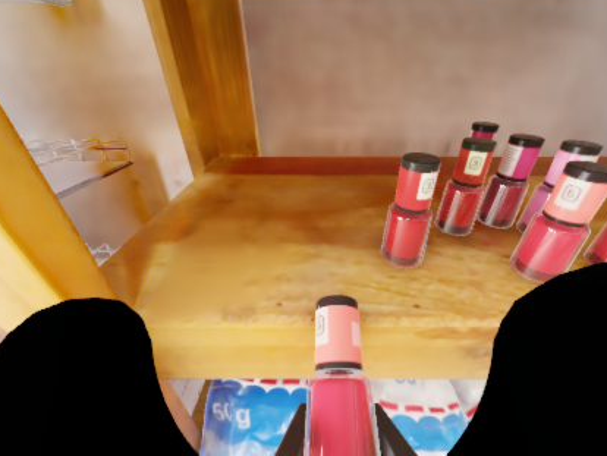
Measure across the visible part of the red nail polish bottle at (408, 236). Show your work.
Real size ≈ 2.7 cm
Endpoints: (384, 232), (426, 240)
Size in the image = √((426 - 384)² + (240 - 232)²) = 43 px
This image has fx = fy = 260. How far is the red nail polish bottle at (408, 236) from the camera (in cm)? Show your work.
Depth = focal length × real size / size in the image = 260 × 2.7 / 43 = 16.3 cm
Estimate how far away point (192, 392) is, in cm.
50.4
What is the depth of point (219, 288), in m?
0.16
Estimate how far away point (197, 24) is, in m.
0.32
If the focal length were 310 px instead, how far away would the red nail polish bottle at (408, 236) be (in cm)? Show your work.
Depth = focal length × real size / size in the image = 310 × 2.7 / 43 = 19.5 cm
